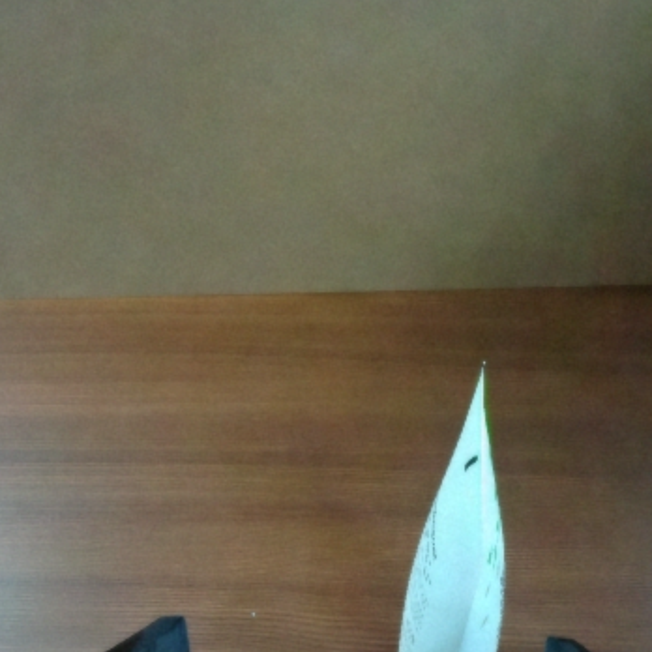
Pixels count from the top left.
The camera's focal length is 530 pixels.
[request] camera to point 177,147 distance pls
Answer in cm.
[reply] About 51.3 cm.
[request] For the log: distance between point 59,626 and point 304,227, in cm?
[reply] About 38.6 cm.
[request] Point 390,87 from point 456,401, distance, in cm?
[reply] About 26.8 cm.
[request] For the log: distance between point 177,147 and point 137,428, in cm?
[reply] About 25.2 cm.
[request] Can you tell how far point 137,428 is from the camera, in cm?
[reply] About 45.6 cm.
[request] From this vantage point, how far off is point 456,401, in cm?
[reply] About 44.1 cm.
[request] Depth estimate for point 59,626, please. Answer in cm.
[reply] About 32.6 cm.
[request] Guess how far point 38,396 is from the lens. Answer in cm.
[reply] About 50.0 cm.
